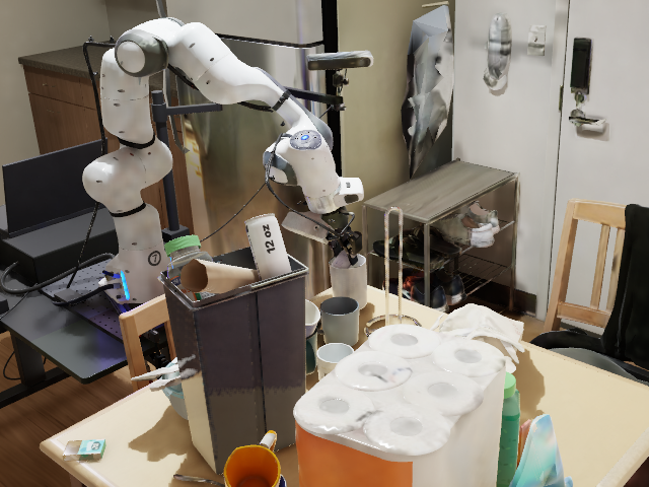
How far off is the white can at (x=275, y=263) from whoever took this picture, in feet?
5 feet
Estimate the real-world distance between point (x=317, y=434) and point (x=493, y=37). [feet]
8 feet
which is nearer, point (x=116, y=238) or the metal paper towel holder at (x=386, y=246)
the metal paper towel holder at (x=386, y=246)
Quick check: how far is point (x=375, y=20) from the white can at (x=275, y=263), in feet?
6 feet
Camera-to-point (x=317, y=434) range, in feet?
4 feet
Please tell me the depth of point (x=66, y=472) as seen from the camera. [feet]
9 feet
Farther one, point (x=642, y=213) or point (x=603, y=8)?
point (x=603, y=8)
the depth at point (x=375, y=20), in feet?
10 feet
